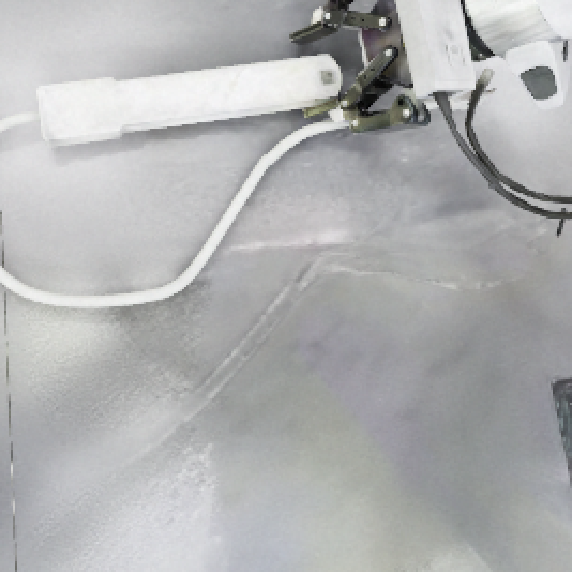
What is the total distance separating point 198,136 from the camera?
0.786 m

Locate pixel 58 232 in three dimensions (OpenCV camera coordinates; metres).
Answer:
(-0.190, -0.044, 0.766)

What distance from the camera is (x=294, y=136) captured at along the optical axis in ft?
2.552

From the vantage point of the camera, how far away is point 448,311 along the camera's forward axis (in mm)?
793

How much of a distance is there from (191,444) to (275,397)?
0.076 m

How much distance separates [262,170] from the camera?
0.777m

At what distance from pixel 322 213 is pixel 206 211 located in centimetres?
9.9

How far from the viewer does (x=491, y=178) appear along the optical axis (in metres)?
0.631

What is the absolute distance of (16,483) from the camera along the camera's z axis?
0.744 m

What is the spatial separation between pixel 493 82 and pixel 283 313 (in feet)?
0.914

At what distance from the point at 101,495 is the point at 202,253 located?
0.204 m

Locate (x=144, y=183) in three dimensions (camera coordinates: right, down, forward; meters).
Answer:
(-0.120, -0.087, 0.777)

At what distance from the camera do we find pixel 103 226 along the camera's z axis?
0.770 metres

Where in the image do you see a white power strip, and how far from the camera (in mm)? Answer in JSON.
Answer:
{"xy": [241, 95], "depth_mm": 764}

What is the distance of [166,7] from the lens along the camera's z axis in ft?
2.607
